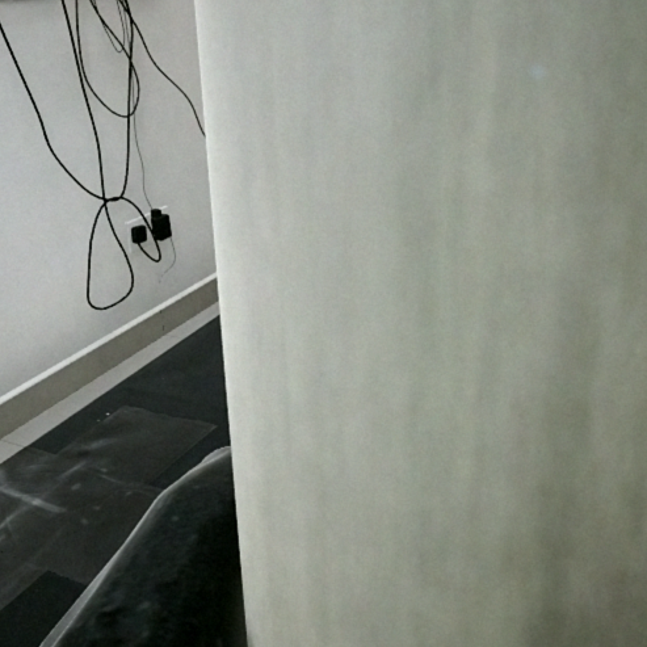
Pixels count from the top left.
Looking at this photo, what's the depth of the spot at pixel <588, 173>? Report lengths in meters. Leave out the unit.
0.032
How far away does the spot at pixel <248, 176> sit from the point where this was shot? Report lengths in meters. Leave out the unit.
0.039
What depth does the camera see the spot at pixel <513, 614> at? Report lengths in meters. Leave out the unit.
0.041
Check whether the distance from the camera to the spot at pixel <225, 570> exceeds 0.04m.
Yes
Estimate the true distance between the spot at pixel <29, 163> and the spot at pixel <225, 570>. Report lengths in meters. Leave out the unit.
1.932
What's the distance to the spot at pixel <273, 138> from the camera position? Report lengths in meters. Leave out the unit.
0.037
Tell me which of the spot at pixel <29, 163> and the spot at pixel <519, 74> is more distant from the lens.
spot at pixel <29, 163>
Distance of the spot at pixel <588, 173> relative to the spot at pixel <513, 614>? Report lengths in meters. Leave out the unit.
0.024
